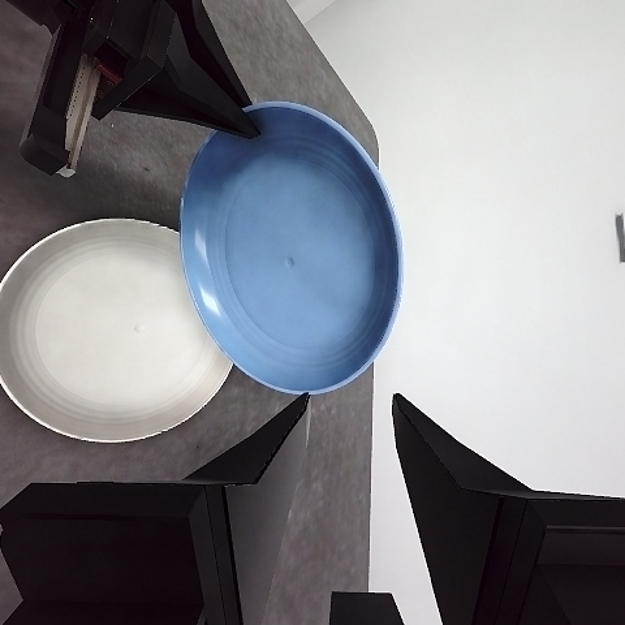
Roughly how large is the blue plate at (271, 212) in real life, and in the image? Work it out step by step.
Real span ≈ 19.5 cm
Edges: (291, 103), (291, 392)
Span in the image = 392 - 103 = 289 px
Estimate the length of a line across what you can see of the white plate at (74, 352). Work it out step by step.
Real span ≈ 18.5 cm
Edges: (57, 232), (143, 438)
Span in the image = √((143 - 57)² + (438 - 232)²) = 223 px
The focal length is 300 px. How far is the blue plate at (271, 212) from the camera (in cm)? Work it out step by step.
Distance from the camera = focal length · real span / span in the image = 300 · 19.5 / 289 = 20.2 cm
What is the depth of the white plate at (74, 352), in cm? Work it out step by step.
Distance from the camera = focal length · real span / span in the image = 300 · 18.5 / 223 = 24.9 cm
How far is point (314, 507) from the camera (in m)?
0.504
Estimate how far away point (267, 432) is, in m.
0.088
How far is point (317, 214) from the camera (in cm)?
20.5
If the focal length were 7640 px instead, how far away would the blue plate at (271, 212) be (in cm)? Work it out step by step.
Distance from the camera = focal length · real span / span in the image = 7640 · 19.5 / 289 = 515.5 cm
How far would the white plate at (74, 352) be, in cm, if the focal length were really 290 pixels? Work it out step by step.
Distance from the camera = focal length · real span / span in the image = 290 · 18.5 / 223 = 24.1 cm
